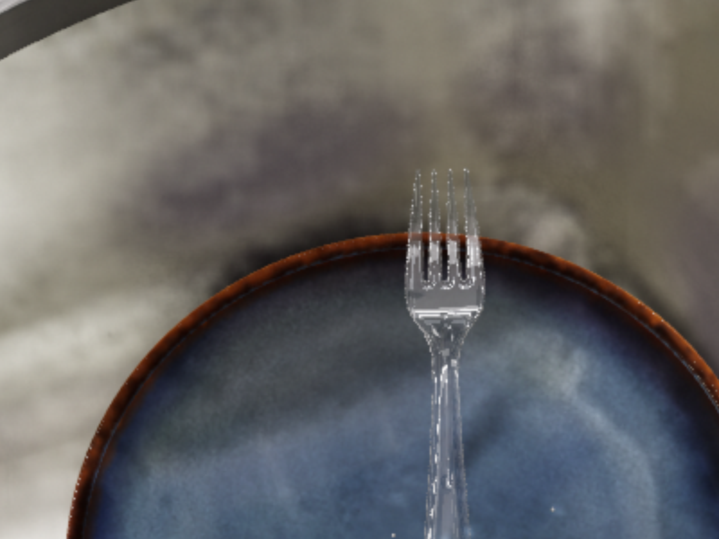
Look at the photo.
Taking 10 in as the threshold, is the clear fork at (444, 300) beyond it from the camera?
No
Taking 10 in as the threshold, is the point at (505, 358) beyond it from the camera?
No
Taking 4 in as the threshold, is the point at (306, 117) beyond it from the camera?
Yes
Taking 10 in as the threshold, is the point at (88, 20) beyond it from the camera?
No
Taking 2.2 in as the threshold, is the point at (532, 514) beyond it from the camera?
Yes
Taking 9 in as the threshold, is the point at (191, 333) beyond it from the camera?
No
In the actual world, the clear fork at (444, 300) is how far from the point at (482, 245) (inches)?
1.0
